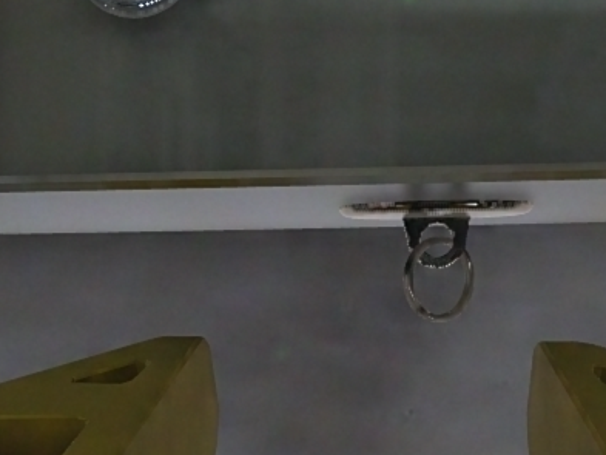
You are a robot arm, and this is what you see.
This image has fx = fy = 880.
Prompt: the camera and the spot at (520, 316) more than 23 centimeters apart?
A: Yes
B: No
Response: B

Prompt: What's the range from the camera to the spot at (292, 141)?
A: 7.7 centimeters
B: 15.1 centimeters
C: 29.7 centimeters
Response: B

Prompt: Tell me the distance from the viewpoint to the spot at (333, 440).
A: 54.7 centimeters
B: 28.6 centimeters
C: 15.0 centimeters
Response: C

Prompt: What is the depth value of the spot at (440, 56)?
A: 14.9 centimeters
B: 28.1 centimeters
C: 7.9 centimeters
Response: A

Prompt: I'm trying to tell which is farther from the camera, the spot at (360, 131) or the spot at (184, 437).
A: the spot at (360, 131)
B: the spot at (184, 437)
Response: A

